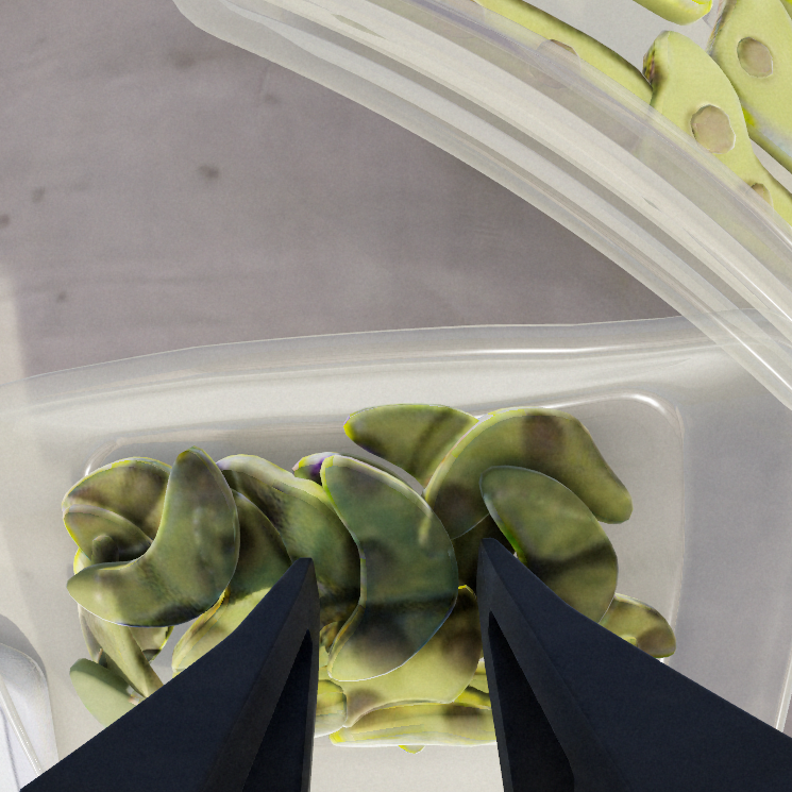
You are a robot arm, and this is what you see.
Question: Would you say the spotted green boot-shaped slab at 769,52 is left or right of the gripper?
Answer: right

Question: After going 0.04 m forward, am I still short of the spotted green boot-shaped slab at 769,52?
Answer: nope

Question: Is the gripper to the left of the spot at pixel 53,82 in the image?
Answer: nope

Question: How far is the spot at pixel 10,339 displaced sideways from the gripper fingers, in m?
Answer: left 0.104 m

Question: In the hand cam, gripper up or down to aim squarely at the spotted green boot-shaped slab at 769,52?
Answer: up

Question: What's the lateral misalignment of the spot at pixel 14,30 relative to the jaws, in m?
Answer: left 0.113 m

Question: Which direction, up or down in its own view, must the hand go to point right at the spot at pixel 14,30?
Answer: up

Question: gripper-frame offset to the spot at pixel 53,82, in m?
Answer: left 0.094 m, up 0.107 m and forward 0.065 m

